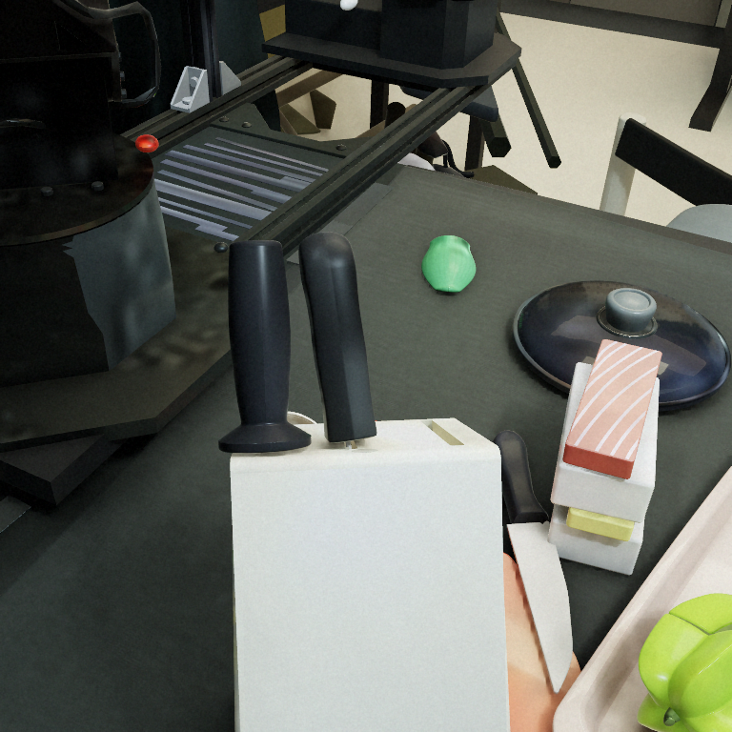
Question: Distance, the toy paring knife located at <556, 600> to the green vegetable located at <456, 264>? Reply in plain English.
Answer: Around 25.4 centimetres, point to point.

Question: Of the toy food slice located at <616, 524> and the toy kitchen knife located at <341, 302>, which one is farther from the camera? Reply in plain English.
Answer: The toy food slice is the farther one.

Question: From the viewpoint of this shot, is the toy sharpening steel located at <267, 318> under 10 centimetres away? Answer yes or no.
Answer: no

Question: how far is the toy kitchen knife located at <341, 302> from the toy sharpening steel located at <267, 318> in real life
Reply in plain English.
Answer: ~1.9 centimetres

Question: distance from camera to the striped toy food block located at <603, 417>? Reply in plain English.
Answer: The camera is 34.3 centimetres from the striped toy food block located at <603, 417>.

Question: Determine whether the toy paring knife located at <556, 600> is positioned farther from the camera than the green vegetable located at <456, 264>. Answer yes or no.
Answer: no

